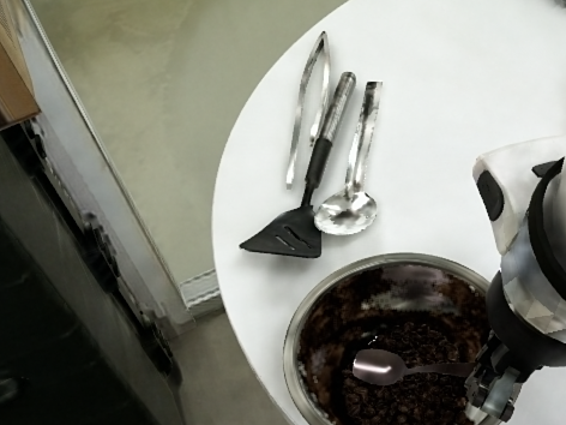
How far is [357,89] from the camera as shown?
3.114ft

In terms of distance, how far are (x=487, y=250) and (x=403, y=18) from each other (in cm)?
40.8

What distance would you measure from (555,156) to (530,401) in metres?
0.290

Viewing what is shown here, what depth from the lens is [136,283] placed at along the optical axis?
146.4 centimetres

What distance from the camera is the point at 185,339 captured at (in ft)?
5.322

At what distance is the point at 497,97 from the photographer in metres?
0.892

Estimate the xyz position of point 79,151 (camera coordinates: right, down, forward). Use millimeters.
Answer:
(-336, -100, 1195)

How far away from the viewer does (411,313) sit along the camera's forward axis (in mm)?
699

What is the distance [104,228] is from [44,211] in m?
0.333

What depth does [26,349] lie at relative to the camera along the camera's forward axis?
90.9 centimetres

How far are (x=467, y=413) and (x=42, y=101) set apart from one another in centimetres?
78.7

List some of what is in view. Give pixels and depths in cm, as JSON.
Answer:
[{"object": "black spatula", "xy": [324, 147], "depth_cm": 86.1}, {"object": "steel bowl", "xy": [443, 294], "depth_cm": 67.6}, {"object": "metal spoon", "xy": [378, 370], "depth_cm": 66.4}, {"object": "metal utensil", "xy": [335, 217], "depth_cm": 80.9}]

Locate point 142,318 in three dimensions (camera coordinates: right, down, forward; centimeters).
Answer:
(-27.5, 20.7, 139.7)

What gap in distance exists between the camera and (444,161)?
0.843m

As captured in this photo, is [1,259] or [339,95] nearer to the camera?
[1,259]

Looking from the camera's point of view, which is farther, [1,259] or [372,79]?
[372,79]

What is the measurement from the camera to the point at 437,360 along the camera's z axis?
2.184 ft

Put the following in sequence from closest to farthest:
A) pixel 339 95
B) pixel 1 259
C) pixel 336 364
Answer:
1. pixel 336 364
2. pixel 1 259
3. pixel 339 95
